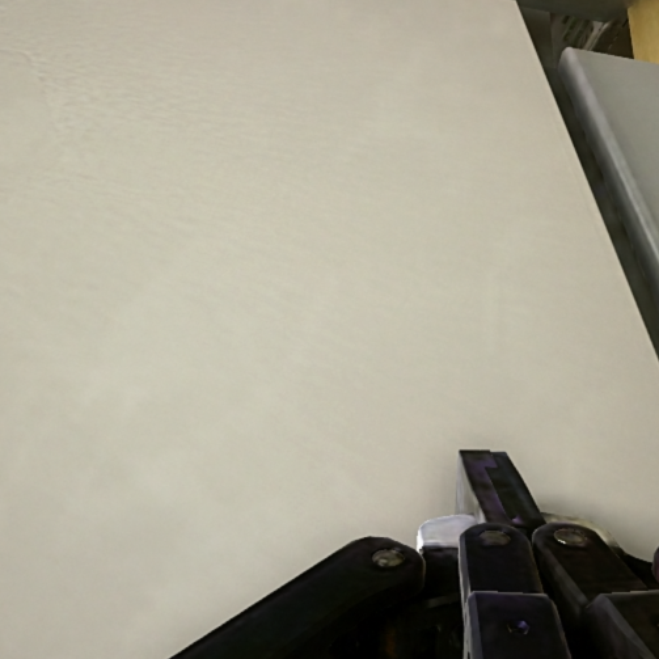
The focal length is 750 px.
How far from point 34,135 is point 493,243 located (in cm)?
15.7

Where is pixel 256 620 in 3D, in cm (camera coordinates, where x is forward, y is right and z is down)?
(10.2, -1.0, 4.0)

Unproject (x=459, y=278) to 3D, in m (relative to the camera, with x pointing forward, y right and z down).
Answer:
(0.238, 0.041, -0.016)

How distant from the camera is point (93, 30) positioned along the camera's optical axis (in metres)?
0.310

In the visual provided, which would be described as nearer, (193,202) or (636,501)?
(636,501)

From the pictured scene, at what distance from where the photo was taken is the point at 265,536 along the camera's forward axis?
0.164 meters

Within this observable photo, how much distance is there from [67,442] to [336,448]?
0.204 ft

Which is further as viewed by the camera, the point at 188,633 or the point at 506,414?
the point at 506,414

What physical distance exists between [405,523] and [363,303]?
0.073 m

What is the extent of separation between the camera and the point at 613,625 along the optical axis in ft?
0.315

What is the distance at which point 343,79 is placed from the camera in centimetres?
31.8

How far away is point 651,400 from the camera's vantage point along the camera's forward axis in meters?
0.213

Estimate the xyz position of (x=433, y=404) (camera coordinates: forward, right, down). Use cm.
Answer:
(19.8, 2.7, 2.0)

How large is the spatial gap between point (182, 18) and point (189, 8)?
0.038 feet

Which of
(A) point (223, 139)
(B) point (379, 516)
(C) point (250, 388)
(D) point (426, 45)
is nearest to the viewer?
(B) point (379, 516)

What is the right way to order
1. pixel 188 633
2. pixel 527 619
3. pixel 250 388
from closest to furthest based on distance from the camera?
pixel 527 619 → pixel 188 633 → pixel 250 388

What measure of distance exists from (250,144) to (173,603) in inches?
6.73

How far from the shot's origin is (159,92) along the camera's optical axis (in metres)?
0.286

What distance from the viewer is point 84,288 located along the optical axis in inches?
8.16

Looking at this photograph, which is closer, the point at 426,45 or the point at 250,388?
the point at 250,388

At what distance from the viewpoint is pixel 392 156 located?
0.282m

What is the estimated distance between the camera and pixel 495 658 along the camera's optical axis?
0.288 ft

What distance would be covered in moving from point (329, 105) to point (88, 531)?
0.200m
